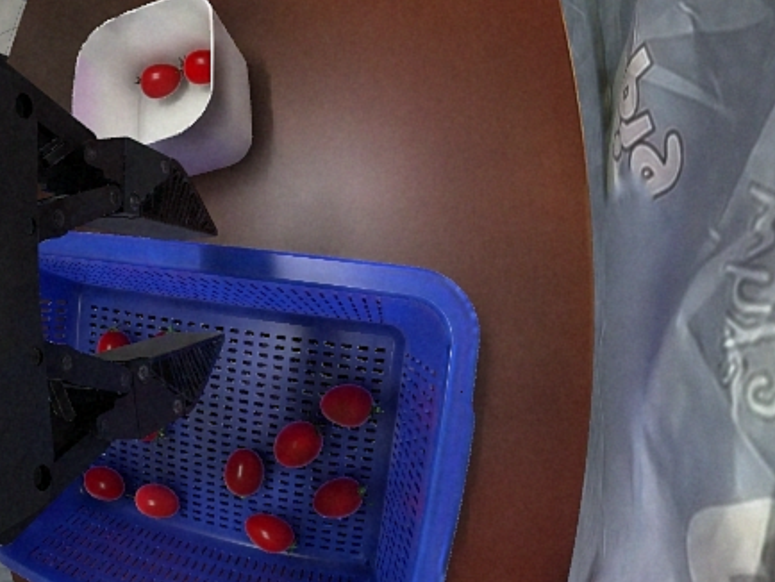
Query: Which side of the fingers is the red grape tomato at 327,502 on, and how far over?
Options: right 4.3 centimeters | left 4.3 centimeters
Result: right 4.3 centimeters
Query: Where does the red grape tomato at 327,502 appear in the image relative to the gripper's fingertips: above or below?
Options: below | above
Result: below
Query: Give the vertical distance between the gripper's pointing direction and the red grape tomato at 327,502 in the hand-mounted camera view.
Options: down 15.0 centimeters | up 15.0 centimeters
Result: down 15.0 centimeters
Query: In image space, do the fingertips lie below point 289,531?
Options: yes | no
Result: no
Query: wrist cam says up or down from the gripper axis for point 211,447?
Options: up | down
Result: down
